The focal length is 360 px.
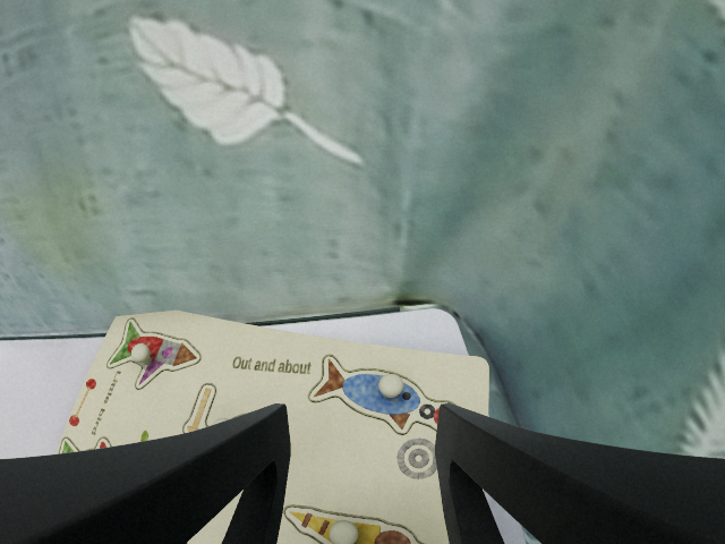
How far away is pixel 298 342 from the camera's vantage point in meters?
0.182

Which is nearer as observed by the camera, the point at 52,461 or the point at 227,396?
the point at 52,461

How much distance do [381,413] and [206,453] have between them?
0.427 ft

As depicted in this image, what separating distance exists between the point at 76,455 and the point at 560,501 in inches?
1.96

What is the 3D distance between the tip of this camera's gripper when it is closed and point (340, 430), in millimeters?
82

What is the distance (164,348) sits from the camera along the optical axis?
0.177 m

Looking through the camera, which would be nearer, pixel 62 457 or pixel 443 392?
pixel 62 457

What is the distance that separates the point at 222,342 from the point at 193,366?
0.021m

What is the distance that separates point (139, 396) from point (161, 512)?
170 millimetres

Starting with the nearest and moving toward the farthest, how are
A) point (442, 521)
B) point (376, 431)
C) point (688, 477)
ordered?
1. point (688, 477)
2. point (442, 521)
3. point (376, 431)

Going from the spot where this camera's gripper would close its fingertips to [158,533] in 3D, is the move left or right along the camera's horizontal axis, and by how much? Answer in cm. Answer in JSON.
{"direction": "left", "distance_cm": 1.9}

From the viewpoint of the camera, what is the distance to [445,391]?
16.2 centimetres

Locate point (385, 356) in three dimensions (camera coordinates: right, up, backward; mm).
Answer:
(12, -43, -176)

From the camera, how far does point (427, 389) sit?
164 mm

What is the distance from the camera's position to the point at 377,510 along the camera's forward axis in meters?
0.125

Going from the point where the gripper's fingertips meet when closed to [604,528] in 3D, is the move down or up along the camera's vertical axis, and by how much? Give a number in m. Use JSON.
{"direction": "up", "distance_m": 0.016}

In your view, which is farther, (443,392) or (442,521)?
(443,392)

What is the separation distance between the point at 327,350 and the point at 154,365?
0.098 meters

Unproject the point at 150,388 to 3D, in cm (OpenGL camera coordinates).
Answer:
(-11.3, -6.2, -16.0)

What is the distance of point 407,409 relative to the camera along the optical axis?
157 millimetres

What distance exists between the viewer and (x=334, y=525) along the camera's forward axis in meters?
0.113

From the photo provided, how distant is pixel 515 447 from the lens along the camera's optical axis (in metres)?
0.038

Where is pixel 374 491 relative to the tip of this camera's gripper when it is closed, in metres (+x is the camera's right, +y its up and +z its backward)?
(0.005, -0.056, -0.054)

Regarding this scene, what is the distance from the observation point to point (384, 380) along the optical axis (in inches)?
6.10

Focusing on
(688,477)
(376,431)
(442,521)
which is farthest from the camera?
(376,431)

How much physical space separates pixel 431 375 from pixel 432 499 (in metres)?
0.061

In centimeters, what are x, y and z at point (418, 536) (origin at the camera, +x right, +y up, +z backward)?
(2.3, -10.8, -11.7)
